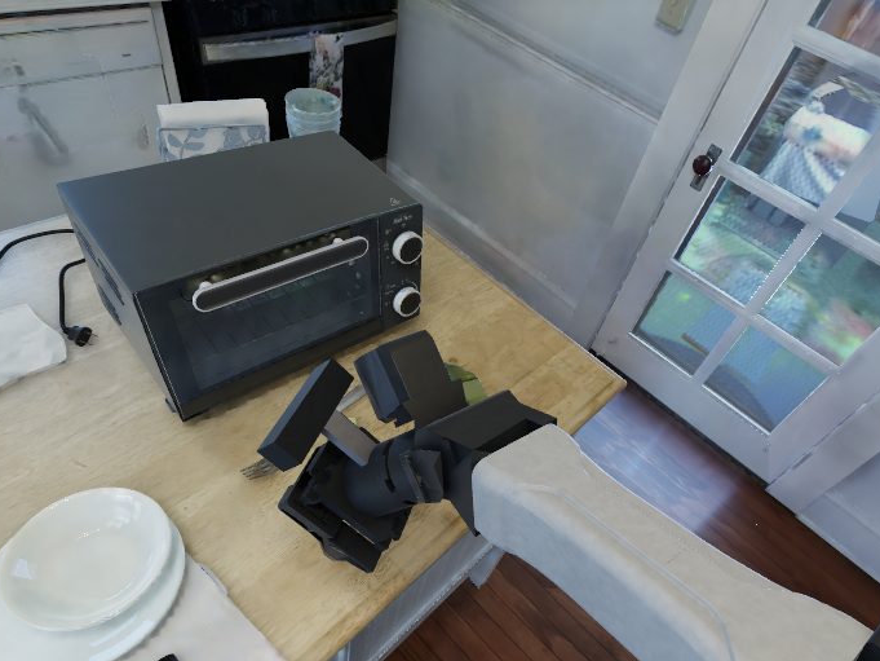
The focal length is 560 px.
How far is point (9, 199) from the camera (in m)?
1.564
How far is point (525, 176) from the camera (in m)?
2.068
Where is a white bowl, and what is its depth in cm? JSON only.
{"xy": [48, 580], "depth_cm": 52.7}
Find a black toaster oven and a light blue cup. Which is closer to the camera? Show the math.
Black toaster oven: pixel (284, 264), depth: about 59.1 cm
Light blue cup: pixel (321, 100), depth: about 97.7 cm
Comparison: 59.1 < 97.7
Answer: black toaster oven
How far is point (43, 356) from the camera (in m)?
0.692
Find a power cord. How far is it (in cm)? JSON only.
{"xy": [83, 339], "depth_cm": 71.9}
